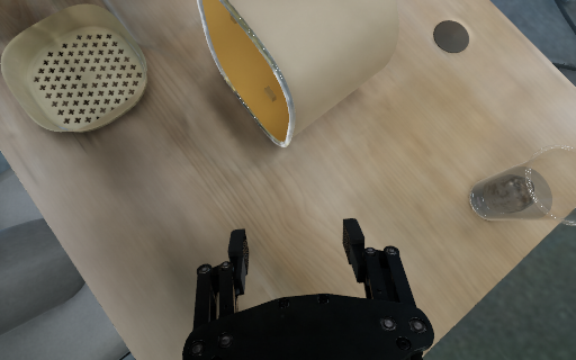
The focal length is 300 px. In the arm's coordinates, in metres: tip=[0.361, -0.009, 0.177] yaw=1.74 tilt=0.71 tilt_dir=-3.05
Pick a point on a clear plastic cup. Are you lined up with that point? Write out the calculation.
Clear plastic cup: at (531, 205)
Where the gripper would land, going straight down: (283, 241)
Gap right in the image ≈ 0.214 m
Gap up in the image ≈ 0.010 m
Image right, in the arm's axes = (cos(yaw), sin(yaw)) = (cos(1.74), sin(1.74)) = (-0.168, 0.986)
Image up, in the arm's axes = (-sin(yaw), cos(yaw)) = (-0.986, -0.168)
Move = gap right × image right + gap up × image up = 0.214 × (-0.168, 0.986) + 0.010 × (-0.986, -0.168) = (-0.046, 0.209) m
Goal = tip + move = (0.361, -0.009) + (-0.046, 0.209) = (0.315, 0.200) m
Distance to move = √((-0.046)² + 0.209²) = 0.214 m
Lined up (within 0.02 m)? 0.214 ≥ 0.02, so no
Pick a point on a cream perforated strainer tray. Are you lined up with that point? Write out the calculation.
Cream perforated strainer tray: at (59, 68)
Where the gripper would land, going straight down: (283, 241)
Gap right in the image ≈ -0.237 m
Gap up in the image ≈ 0.219 m
Image right, in the arm's axes = (cos(yaw), sin(yaw)) = (cos(1.74), sin(1.74)) = (-0.168, 0.986)
Image up, in the arm's axes = (-sin(yaw), cos(yaw)) = (-0.986, -0.168)
Move = gap right × image right + gap up × image up = -0.237 × (-0.168, 0.986) + 0.219 × (-0.986, -0.168) = (-0.176, -0.270) m
Goal = tip + move = (0.361, -0.009) + (-0.176, -0.270) = (0.185, -0.279) m
Distance to move = √((-0.176)² + (-0.270)²) = 0.322 m
Lined up (within 0.02 m)? 0.322 ≥ 0.02, so no
